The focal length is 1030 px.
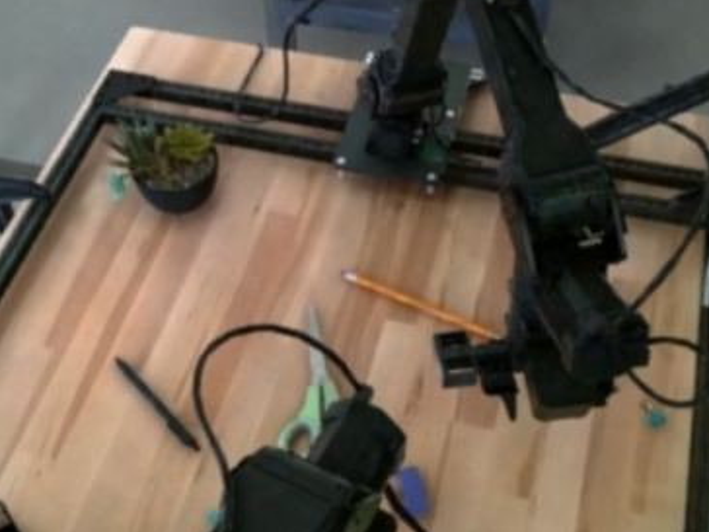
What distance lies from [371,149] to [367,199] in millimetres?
60

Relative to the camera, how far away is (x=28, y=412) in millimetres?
1013

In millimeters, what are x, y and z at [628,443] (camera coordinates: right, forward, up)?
(260, 989, -168)

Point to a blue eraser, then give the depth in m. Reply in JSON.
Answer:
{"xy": [417, 501], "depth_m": 0.943}

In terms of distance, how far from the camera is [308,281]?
1.111m

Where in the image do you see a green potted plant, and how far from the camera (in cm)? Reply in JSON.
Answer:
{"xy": [180, 172], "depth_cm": 113.9}

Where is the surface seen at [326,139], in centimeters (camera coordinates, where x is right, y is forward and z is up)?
(-3.4, 124.6, 15.4)

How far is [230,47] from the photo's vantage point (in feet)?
4.442

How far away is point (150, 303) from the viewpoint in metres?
1.095

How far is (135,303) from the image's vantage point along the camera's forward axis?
1095mm

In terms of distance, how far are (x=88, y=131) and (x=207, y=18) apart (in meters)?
1.537

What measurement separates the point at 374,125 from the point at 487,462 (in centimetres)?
41.4

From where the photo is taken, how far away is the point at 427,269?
112.0 cm

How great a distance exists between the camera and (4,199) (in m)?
1.160

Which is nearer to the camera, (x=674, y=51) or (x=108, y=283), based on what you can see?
(x=108, y=283)

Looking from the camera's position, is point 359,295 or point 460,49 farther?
point 460,49

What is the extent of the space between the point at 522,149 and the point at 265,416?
40.6 cm

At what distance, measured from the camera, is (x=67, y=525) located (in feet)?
3.079

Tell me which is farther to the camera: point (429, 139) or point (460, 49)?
point (460, 49)

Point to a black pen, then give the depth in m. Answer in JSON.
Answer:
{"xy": [141, 384], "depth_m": 1.019}
